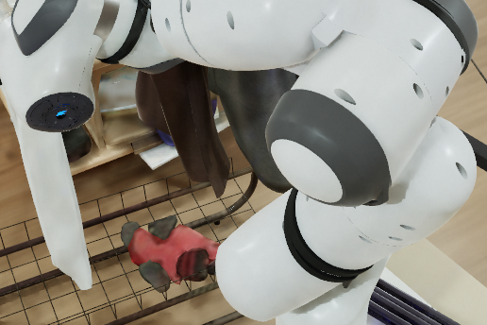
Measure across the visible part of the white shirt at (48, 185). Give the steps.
Physical span ≈ 6.0 cm
Edge pixels: (31, 191), (72, 179)
Apparent span = √((72 - 31)² + (191 - 179)²) = 43 px
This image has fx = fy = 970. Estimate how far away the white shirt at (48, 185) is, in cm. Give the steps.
Distance from the camera = focal length · physical span / apparent span = 970 · 6.0 / 43 = 135.3 cm
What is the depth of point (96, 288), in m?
2.33
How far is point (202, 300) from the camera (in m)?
2.32
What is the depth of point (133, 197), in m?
2.55
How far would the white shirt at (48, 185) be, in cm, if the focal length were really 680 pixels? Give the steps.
Distance from the camera = focal length · physical span / apparent span = 680 · 6.0 / 43 = 94.9 cm
